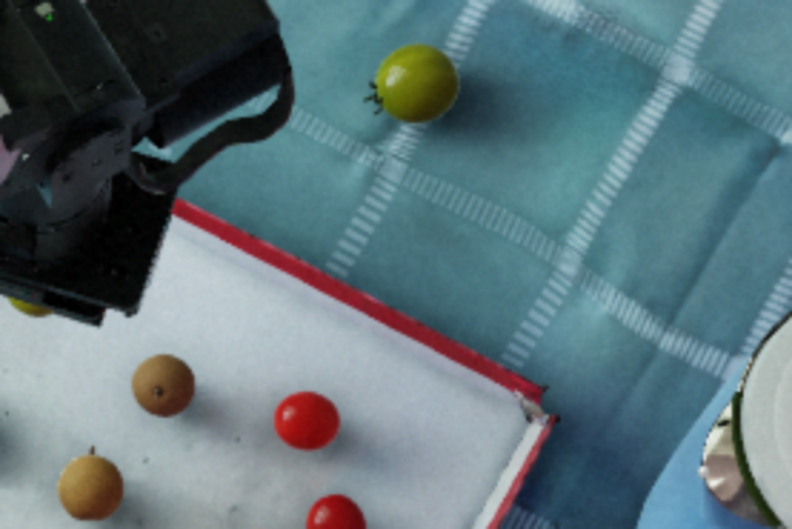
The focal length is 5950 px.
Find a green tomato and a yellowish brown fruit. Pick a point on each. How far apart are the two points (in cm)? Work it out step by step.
Green tomato: at (421, 67), depth ~ 256.8 cm
Yellowish brown fruit: at (81, 493), depth ~ 251.1 cm
Offset in the image plane ~ 23.3 cm
Depth offset = 256.8 - 251.1 = 5.7 cm
Straight-line distance = sqrt(offset in the image plane**2 + depth offset**2) = sqrt(23.3**2 + 5.7**2) = 24.0 cm
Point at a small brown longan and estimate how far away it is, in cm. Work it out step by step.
Pixel: (164, 384)
Edges: (132, 386), (194, 386)
Apparent span = 194 - 132 = 62 px
True span ~ 2.6 cm
Distance from the camera = focal length * true span / apparent span = 5950 * 2.6 / 62 = 249.5 cm
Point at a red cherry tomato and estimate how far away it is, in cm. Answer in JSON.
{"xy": [338, 518], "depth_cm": 251.6}
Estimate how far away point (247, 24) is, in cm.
228.9
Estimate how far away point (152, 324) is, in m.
2.563
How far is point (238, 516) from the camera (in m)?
2.540
